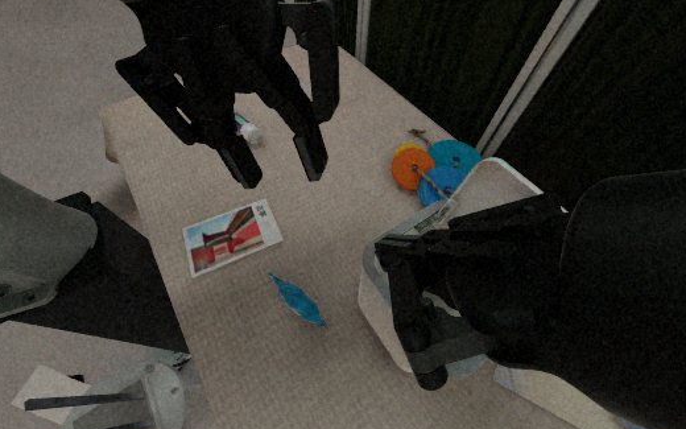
In terms of distance to the camera, between the orange disc near (399, 169) and point (401, 292) the larger belongs to the orange disc near (399, 169).
A string stretched from the orange disc near (399, 169) to point (276, 107) would measure 15 in.
Comparing how far point (640, 380) and point (160, 95) are from the camera, the nearer is point (640, 380).
Looking through the camera, point (625, 207) is about 3 in away.
Of point (548, 321) and point (276, 107), nearest the camera position is point (548, 321).
From where the picture was taken, point (501, 302) is about 4 in away.
